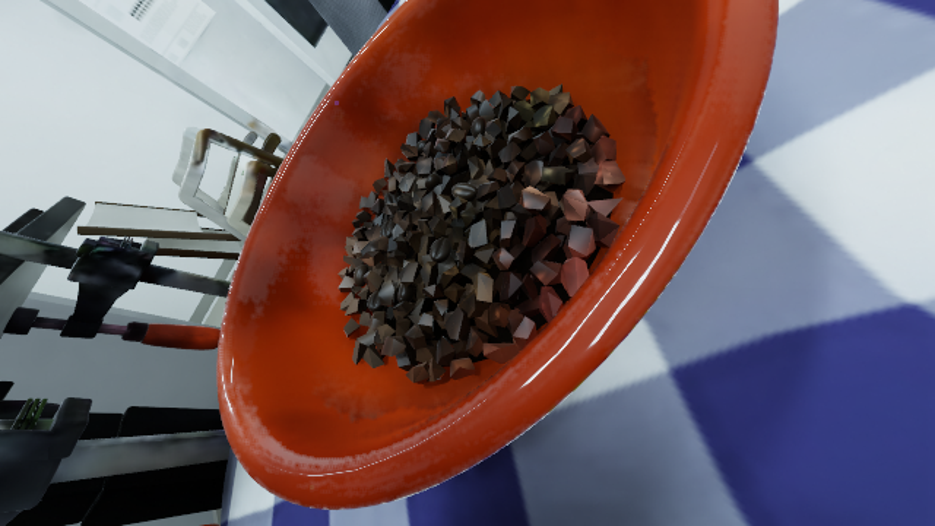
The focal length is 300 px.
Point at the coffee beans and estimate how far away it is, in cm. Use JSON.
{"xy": [517, 170], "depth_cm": 9.8}
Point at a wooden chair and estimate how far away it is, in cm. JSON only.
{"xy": [186, 227], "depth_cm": 125.8}
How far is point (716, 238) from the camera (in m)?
0.08
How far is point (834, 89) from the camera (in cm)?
7.3
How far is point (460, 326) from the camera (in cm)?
8.8
